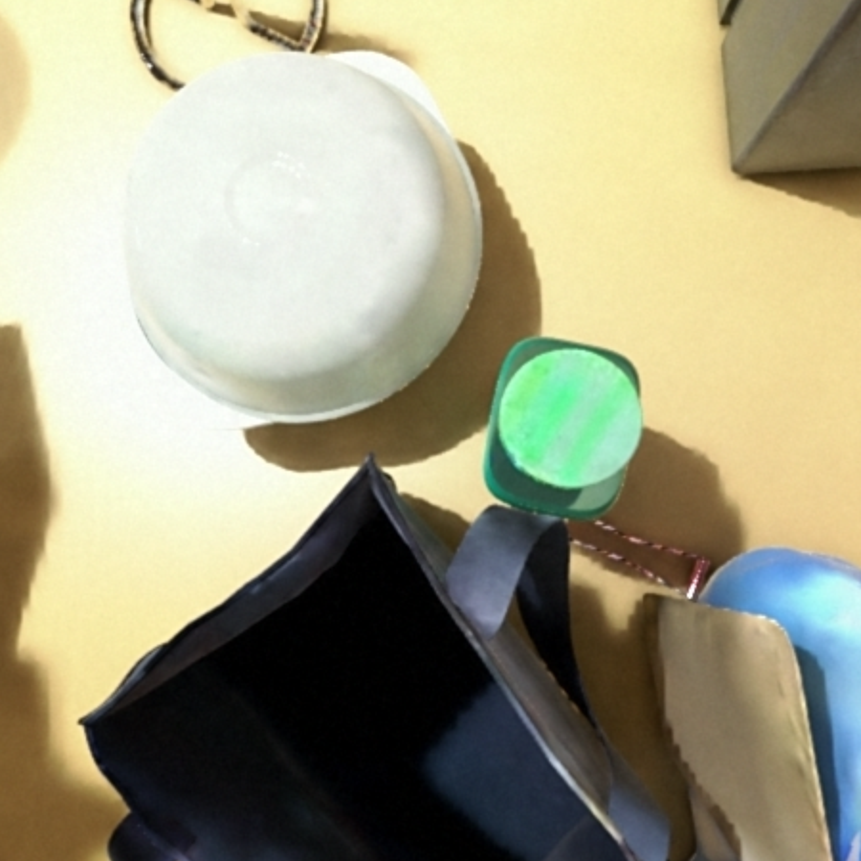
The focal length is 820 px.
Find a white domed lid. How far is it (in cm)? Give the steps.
Pixel: (280, 303)
Edges: (301, 52), (301, 422)
Size in the image = 422 - 52 = 370 px
Physical size ≈ 19.0 cm
Distance from the camera = focal length · physical size / size in the image = 820 · 19.0 / 370 = 42.1 cm
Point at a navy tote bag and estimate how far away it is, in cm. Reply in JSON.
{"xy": [362, 657], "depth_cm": 52.4}
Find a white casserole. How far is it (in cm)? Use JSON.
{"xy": [203, 410], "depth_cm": 46.1}
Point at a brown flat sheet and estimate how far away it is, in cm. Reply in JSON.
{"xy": [710, 693], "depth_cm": 38.7}
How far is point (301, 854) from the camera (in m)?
0.321
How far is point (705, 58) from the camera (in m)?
0.545
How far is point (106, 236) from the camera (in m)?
0.565
